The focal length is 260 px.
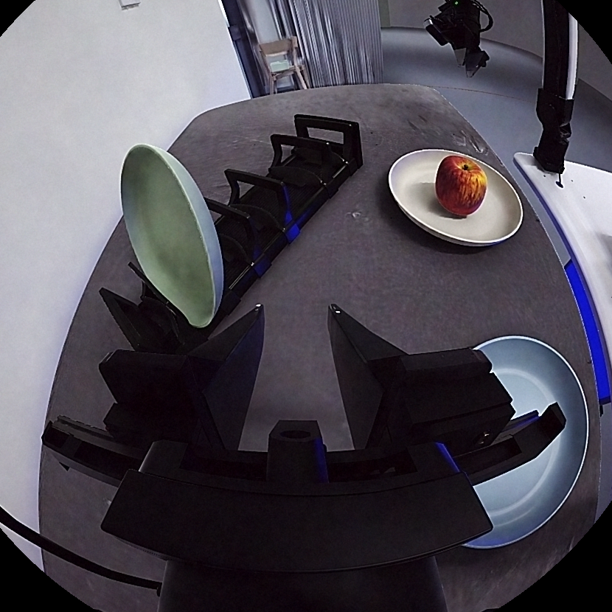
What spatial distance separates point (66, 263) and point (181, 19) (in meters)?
0.893

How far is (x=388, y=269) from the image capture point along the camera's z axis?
28.4 cm

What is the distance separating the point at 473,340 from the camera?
0.231 metres

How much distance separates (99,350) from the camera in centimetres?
29.8

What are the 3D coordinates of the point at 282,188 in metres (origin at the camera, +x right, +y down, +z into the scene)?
(-0.026, -0.128, 0.268)

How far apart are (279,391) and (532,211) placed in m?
0.435

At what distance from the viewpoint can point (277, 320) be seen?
278 mm

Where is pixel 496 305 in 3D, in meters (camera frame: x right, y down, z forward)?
(0.210, 0.004, 0.240)

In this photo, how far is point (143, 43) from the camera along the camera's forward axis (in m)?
0.340

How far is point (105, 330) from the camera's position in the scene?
0.312 m

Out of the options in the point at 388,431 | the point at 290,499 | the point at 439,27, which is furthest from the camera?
the point at 439,27

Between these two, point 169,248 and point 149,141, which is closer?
point 169,248

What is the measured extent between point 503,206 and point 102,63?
81.1 cm

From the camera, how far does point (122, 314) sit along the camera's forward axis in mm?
228

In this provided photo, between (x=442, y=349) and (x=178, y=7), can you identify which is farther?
(x=178, y=7)

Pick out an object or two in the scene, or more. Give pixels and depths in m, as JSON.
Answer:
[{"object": "red apple", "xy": [455, 181], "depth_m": 0.251}, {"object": "black plate rack", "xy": [250, 243], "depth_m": 0.282}, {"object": "green plate", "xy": [164, 198], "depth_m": 0.225}]

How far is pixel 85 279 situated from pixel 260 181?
381 mm

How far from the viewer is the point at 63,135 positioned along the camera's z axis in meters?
0.253
